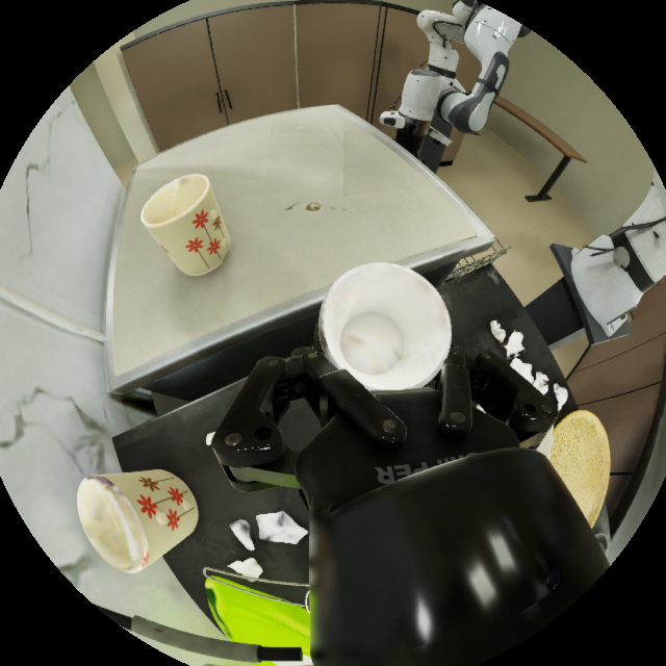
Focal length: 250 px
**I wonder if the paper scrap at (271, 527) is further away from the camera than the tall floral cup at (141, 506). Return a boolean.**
true

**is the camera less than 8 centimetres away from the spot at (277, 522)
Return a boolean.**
false

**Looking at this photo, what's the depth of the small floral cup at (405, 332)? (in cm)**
15.9

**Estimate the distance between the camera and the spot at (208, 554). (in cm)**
16.2

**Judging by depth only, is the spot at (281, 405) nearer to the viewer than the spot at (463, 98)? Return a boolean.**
true

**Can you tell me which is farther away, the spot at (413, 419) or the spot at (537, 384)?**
spot at (537, 384)

